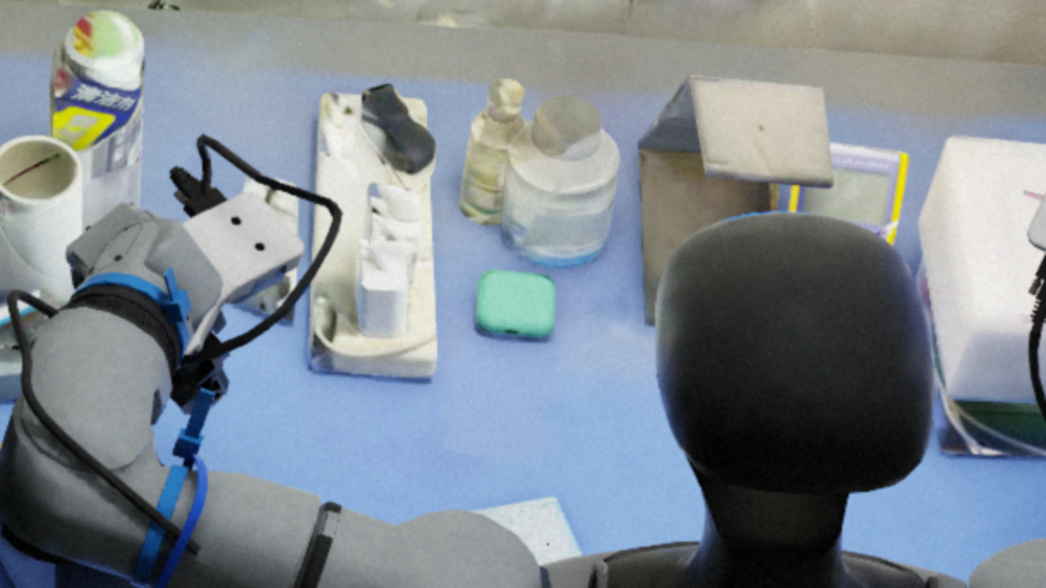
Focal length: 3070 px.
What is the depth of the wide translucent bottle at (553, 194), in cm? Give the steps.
True size ≈ 7.0 cm
Endpoints: (504, 188), (613, 203)
Size in pixels = √((613 − 504)² + (203 − 188)²) = 110 px
Distance = focal length × true size ÷ size in pixels = 3070 × 7.0 ÷ 110 = 195.4 cm
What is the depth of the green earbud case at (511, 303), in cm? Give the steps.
True size ≈ 4.9 cm
Endpoints: (476, 300), (555, 307)
Size in pixels = √((555 − 476)² + (307 − 300)²) = 79 px
Distance = focal length × true size ÷ size in pixels = 3070 × 4.9 ÷ 79 = 190.4 cm
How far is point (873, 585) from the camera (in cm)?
134.2
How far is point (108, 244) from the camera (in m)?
1.506
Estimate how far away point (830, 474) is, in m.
1.204
